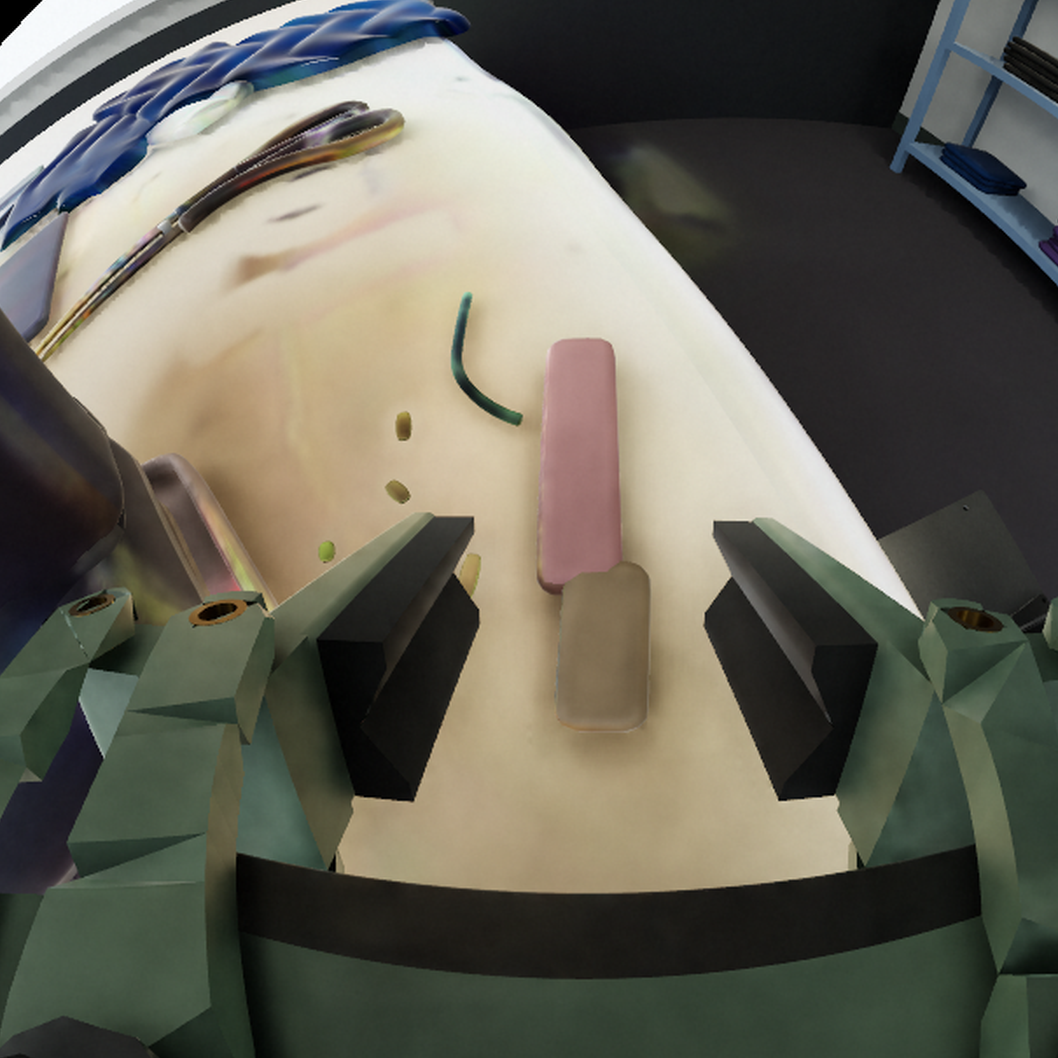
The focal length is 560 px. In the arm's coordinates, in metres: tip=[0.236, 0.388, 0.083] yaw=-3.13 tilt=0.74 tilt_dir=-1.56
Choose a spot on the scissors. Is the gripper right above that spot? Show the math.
Scissors: pixel (312, 132)
Going straight down, the gripper lands at: (592, 587)
Offset right in the picture ≈ -0.152 m
Offset up in the picture ≈ 0.256 m
Picture right, in the arm's axes = (cos(yaw), sin(yaw)) = (cos(-3.13), sin(-3.13)) = (-1.000, -0.012)
Picture up, in the arm's axes = (-sin(yaw), cos(yaw)) = (0.012, -1.000)
Move = offset right * picture right + offset up * picture up = -0.152 * (-1.000, -0.012) + 0.256 * (0.012, -1.000) = (0.155, -0.254) m
Goal = tip + move = (0.236, 0.388) + (0.155, -0.254) = (0.391, 0.134) m
Length of the move = sqrt(0.155^2 + (-0.254)^2) = 0.298 m
Lined up (within 0.02 m)? 0.298 >= 0.02, so no
